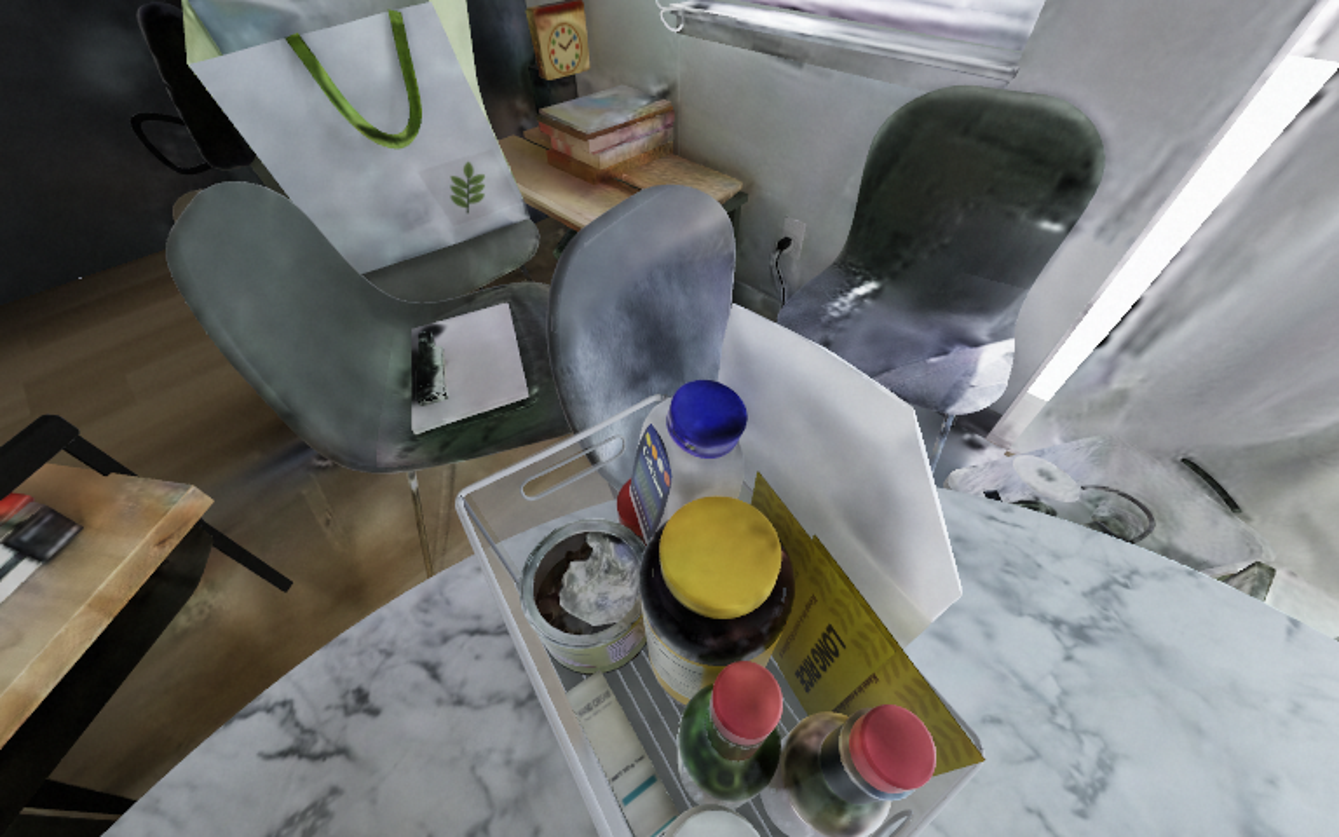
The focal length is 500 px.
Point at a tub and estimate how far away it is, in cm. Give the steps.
Position in the image: (595, 597)
Edges: (581, 519), (584, 674)
Span in the image = √((584 - 581)² + (674 - 519)²) = 155 px
True span ≈ 10.2 cm
Depth = focal length · true span / span in the image = 500 · 10.2 / 155 = 32.9 cm
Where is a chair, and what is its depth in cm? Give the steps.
Position in the image: (947, 290)
Edges: (856, 210), (1024, 301)
Span in the image = √((1024 - 856)² + (301 - 210)²) = 191 px
True span ≈ 40.6 cm
Depth = focal length · true span / span in the image = 500 · 40.6 / 191 = 106.3 cm
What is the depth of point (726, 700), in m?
0.172
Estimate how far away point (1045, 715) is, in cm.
32.7
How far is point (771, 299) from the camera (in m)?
1.684
